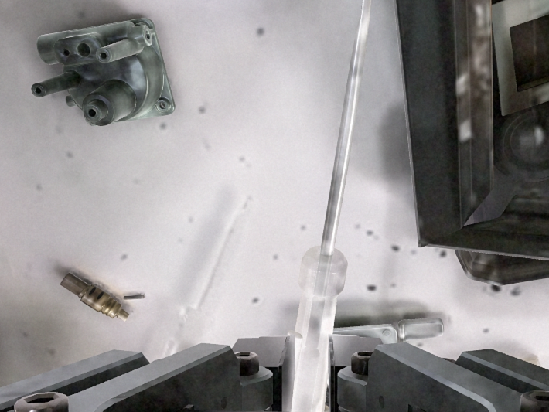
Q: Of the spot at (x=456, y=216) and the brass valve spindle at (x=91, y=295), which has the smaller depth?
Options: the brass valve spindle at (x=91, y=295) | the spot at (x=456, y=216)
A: the spot at (x=456, y=216)
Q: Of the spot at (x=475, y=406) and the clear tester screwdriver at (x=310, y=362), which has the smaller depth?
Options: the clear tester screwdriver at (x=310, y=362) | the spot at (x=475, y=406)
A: the spot at (x=475, y=406)
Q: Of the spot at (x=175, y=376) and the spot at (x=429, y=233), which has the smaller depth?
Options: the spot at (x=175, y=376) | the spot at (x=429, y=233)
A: the spot at (x=175, y=376)
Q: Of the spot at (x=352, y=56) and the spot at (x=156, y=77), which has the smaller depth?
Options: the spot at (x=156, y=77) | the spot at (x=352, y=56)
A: the spot at (x=352, y=56)
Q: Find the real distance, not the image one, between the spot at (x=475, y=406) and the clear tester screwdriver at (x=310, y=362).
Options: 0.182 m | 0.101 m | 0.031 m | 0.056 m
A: 0.101 m
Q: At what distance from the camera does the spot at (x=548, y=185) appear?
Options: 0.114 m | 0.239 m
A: 0.239 m
